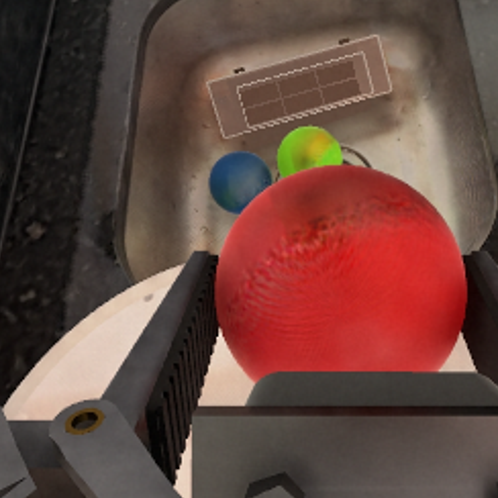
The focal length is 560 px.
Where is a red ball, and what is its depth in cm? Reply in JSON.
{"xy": [352, 305], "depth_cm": 12.6}
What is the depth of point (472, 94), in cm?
50.8
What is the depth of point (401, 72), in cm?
69.1
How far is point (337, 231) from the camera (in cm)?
13.0
